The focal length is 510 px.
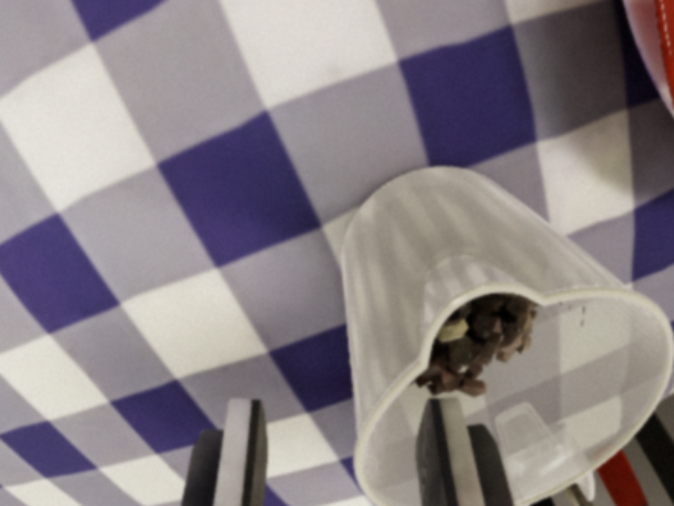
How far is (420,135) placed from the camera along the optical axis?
15.8 cm

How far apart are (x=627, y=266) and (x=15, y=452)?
320mm

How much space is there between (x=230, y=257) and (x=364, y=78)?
0.249 feet

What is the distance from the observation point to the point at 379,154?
0.16 meters

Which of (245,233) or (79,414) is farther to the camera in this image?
(79,414)

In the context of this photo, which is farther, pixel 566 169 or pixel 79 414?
pixel 79 414

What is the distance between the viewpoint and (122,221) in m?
0.16

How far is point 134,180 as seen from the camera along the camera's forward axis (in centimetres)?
15.3

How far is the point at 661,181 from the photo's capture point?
179mm

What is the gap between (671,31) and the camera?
0.09m

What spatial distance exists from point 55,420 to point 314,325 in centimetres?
13.8

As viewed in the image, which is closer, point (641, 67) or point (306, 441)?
point (641, 67)

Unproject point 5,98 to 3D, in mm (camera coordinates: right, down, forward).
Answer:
(-104, -49, 131)

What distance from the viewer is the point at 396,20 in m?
0.14

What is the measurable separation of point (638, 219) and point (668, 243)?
2.8 cm

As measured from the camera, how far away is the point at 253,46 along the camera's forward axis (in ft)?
0.45

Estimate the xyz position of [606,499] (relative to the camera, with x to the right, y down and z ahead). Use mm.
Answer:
(874, 791, 1342)
